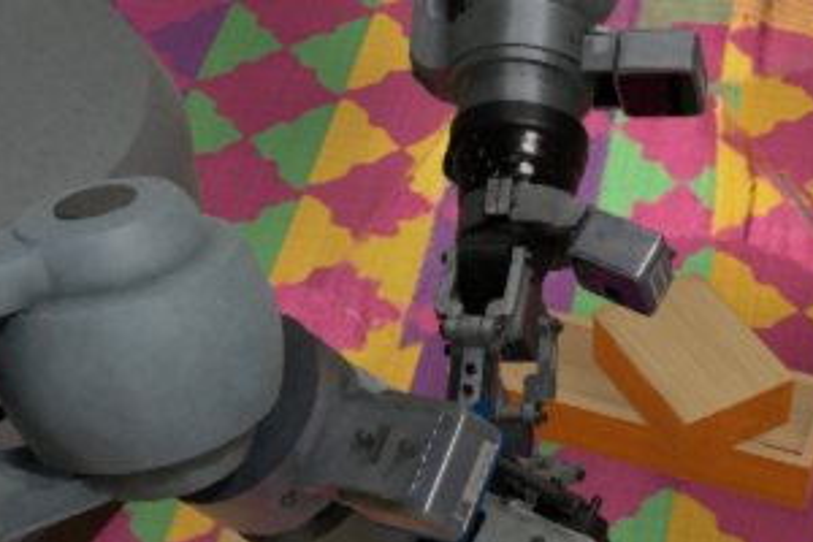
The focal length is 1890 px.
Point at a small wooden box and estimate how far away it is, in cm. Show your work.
Position in the image: (662, 364)
Edge pixels: (637, 412), (744, 322)
Span in the image = sqrt((744 - 637)^2 + (412 - 322)^2) = 140 px
Physical span ≈ 8.6 cm
Distance = focal length * physical span / span in the image = 1890 * 8.6 / 140 = 116.1 cm
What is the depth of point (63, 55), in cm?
102.5
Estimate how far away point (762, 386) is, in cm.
112.8
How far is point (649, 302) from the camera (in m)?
0.889
